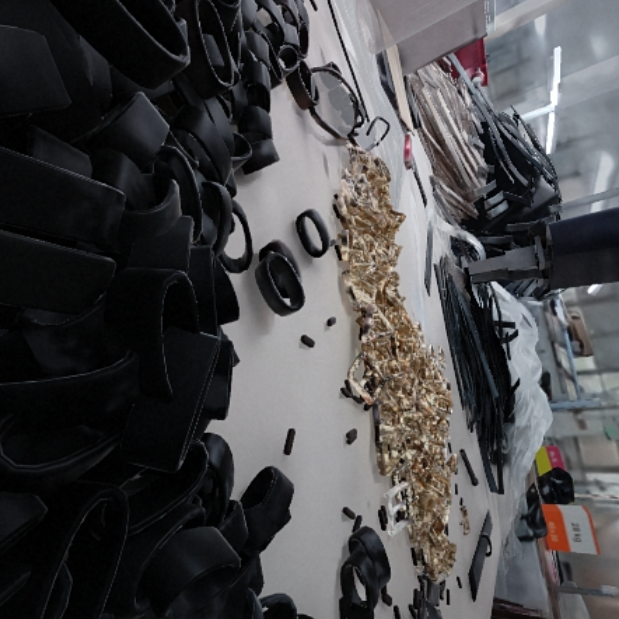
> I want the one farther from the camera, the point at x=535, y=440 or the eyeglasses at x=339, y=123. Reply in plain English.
I think the point at x=535, y=440.
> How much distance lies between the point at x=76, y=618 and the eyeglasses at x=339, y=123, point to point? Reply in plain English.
Around 255mm.
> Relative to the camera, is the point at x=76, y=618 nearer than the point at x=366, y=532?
yes
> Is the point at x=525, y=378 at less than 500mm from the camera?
no
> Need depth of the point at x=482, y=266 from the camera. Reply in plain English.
That's 520mm.
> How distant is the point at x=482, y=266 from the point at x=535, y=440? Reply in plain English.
Estimated: 429mm.
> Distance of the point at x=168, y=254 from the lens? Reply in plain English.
The point at x=168, y=254 sits about 62mm away.
